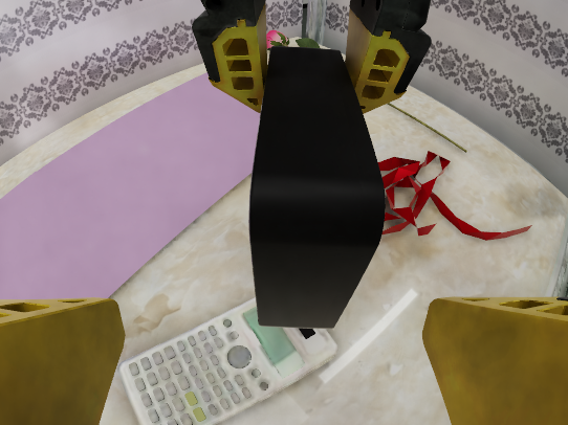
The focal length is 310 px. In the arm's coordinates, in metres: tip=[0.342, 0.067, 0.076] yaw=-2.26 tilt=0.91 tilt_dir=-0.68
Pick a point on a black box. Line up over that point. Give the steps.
Black box: pixel (314, 197)
Spot straight below the gripper: (270, 394)
Error right in the image ≈ 0.012 m
Error up in the image ≈ 0.034 m
Image right, in the arm's axes = (cos(yaw), sin(yaw)) = (cos(-2.26), sin(-2.26)) = (-0.636, -0.772)
Image up, in the arm's axes = (-sin(yaw), cos(yaw)) = (0.772, -0.636)
Move = error right · image right + error up · image up = 0.012 · (-0.636, -0.772) + 0.034 · (0.772, -0.636) = (0.019, -0.031) m
New position = tip + move = (0.342, 0.067) + (0.019, -0.031) = (0.361, 0.036) m
Distance to move = √(0.019² + (-0.031)²) = 0.036 m
Already lined up (within 0.02 m)? 0.036 ≥ 0.02, so no
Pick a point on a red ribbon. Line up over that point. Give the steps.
Red ribbon: pixel (399, 172)
Spot straight below the gripper: (270, 394)
Error right in the image ≈ 0.160 m
Error up in the image ≈ 0.242 m
Image right, in the arm's axes = (cos(yaw), sin(yaw)) = (cos(-2.26), sin(-2.26)) = (-0.636, -0.772)
Image up, in the arm's axes = (-sin(yaw), cos(yaw)) = (0.772, -0.636)
Move = error right · image right + error up · image up = 0.160 · (-0.636, -0.772) + 0.242 · (0.772, -0.636) = (0.085, -0.277) m
New position = tip + move = (0.342, 0.067) + (0.085, -0.277) = (0.427, -0.210) m
Distance to move = √(0.085² + (-0.277)²) = 0.290 m
Already lined up (within 0.02 m)? 0.290 ≥ 0.02, so no
